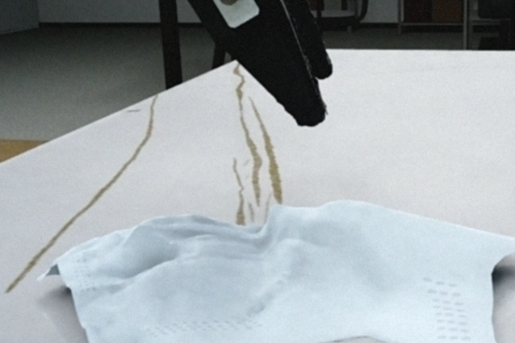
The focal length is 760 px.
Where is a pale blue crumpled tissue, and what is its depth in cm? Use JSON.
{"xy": [346, 258], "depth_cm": 26.3}
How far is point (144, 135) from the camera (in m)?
0.510
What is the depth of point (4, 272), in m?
0.297
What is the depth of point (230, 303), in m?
0.251
